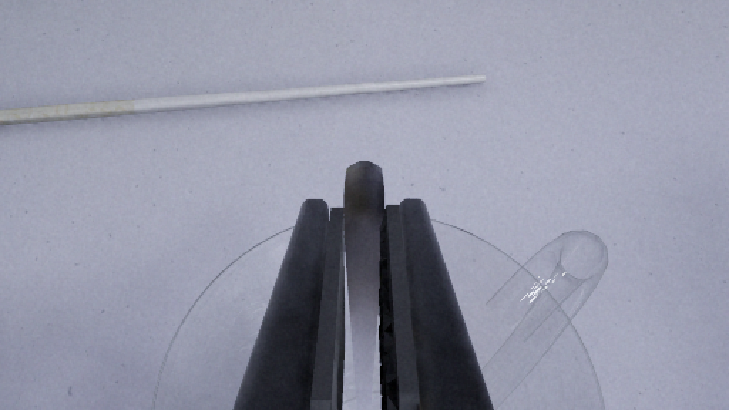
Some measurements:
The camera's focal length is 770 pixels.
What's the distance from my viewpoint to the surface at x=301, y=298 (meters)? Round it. Close to 0.09 m.
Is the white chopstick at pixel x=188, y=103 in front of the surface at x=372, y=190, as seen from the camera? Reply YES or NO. NO
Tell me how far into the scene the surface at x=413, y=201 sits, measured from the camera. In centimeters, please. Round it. It's roughly 12 cm from the lens.
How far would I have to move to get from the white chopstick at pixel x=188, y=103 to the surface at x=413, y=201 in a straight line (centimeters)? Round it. 23 cm or so.
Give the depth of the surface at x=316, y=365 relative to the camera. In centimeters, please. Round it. The depth is 8 cm.
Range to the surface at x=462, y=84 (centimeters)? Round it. 33 cm, roughly.
